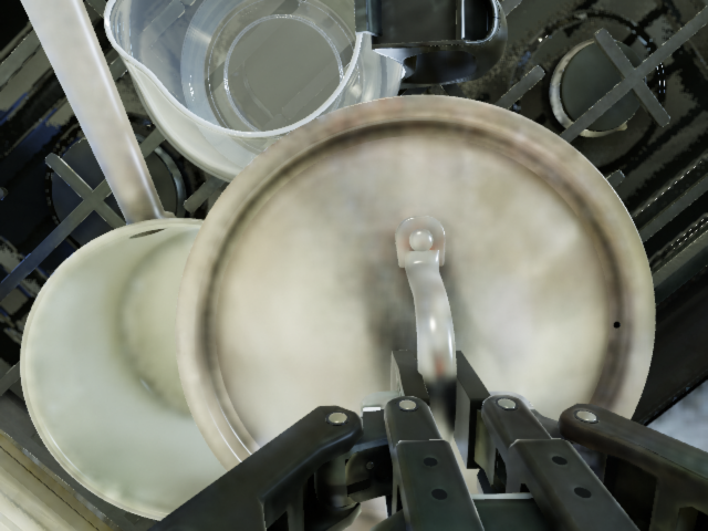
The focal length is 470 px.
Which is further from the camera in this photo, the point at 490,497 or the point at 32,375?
the point at 32,375

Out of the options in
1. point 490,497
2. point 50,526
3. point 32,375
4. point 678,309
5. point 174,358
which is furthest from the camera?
point 50,526

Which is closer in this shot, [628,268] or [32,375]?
[628,268]

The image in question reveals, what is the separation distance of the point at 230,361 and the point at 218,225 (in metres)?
0.059

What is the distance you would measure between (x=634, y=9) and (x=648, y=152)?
0.120 m

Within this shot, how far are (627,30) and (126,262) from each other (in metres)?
0.440

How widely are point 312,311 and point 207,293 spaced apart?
4.7 centimetres

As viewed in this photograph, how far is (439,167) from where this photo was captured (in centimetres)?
18.3

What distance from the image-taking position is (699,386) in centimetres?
30.7

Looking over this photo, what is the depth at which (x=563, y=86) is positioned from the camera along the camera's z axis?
1.245ft

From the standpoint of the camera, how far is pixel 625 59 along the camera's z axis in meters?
0.342

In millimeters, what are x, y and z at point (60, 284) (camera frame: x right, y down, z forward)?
(-167, 11, 267)

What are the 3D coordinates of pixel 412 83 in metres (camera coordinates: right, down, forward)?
(0.038, -0.118, 0.306)

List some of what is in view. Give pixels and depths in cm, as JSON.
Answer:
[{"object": "stove grate", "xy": [637, 86], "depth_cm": 34.7}]

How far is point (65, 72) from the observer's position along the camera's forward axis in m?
0.236

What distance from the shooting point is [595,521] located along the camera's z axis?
0.252 ft

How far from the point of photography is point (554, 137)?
177mm

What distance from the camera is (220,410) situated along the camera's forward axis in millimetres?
205
